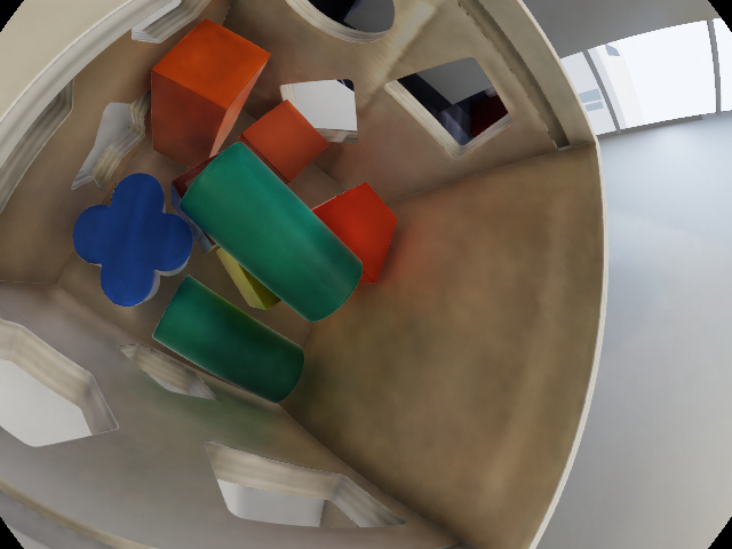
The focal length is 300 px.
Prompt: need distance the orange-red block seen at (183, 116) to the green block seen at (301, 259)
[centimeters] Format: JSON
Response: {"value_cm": 6.4}

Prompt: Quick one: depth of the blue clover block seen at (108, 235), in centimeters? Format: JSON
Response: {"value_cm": 6.8}

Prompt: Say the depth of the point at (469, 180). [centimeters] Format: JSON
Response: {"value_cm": 11.7}

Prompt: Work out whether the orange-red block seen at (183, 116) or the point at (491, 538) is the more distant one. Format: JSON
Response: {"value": "orange-red block seen at (183, 116)"}

